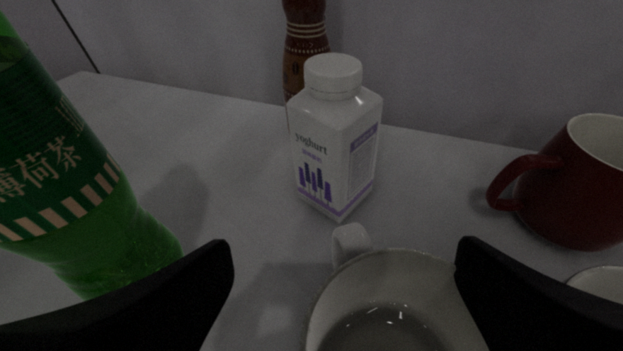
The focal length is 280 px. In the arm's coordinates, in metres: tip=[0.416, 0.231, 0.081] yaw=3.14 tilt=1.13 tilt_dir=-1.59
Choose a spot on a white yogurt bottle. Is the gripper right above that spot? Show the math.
White yogurt bottle: at (335, 96)
Where the gripper would land: (342, 287)
Error right in the image ≈ -0.005 m
Error up in the image ≈ 0.106 m
Image right, in the arm's axes = (cos(yaw), sin(yaw)) = (cos(3.14), sin(3.14)) = (-1.000, 0.002)
Image up, in the arm's axes = (-sin(yaw), cos(yaw)) = (-0.002, -1.000)
Move = error right × image right + error up × image up = -0.005 × (-1.000, 0.002) + 0.106 × (-0.002, -1.000) = (0.005, -0.106) m
Goal = tip + move = (0.416, 0.231) + (0.005, -0.106) = (0.421, 0.125) m
Distance to move = √(0.005² + (-0.106)²) = 0.106 m
Lined up (within 0.02 m)? 0.106 ≥ 0.02, so no
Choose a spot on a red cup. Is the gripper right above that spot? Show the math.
Red cup: at (580, 183)
Where the gripper would land: (342, 287)
Error right in the image ≈ 0.167 m
Error up in the image ≈ 0.075 m
Image right, in the arm's axes = (cos(yaw), sin(yaw)) = (cos(3.14), sin(3.14)) = (-1.000, 0.002)
Image up, in the arm's axes = (-sin(yaw), cos(yaw)) = (-0.002, -1.000)
Move = error right × image right + error up × image up = 0.167 × (-1.000, 0.002) + 0.075 × (-0.002, -1.000) = (-0.167, -0.075) m
Goal = tip + move = (0.416, 0.231) + (-0.167, -0.075) = (0.249, 0.156) m
Distance to move = √((-0.167)² + (-0.075)²) = 0.183 m
Lined up (within 0.02 m)? 0.183 ≥ 0.02, so no
